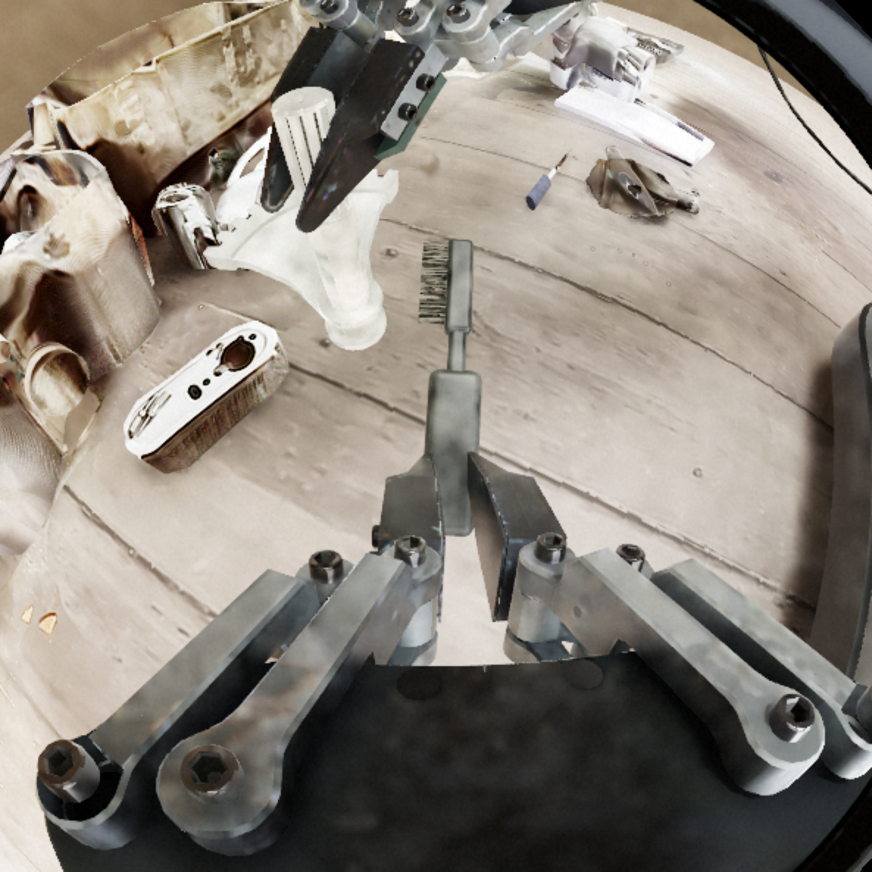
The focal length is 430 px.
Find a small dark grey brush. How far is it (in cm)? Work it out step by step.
Pixel: (443, 416)
Endpoints: (428, 388), (482, 386)
Span in pixels = √((482 − 428)² + (388 − 386)²) = 54 px
Real span ≈ 1.7 cm
Distance from the camera = focal length × real span ÷ span in pixels = 430 × 1.7 ÷ 54 = 13.5 cm
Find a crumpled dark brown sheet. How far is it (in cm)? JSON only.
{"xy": [615, 174], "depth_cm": 36.5}
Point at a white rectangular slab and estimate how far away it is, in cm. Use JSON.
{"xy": [609, 108], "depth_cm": 45.3}
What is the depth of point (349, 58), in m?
0.088
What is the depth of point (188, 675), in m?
0.035
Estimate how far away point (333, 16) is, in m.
0.075
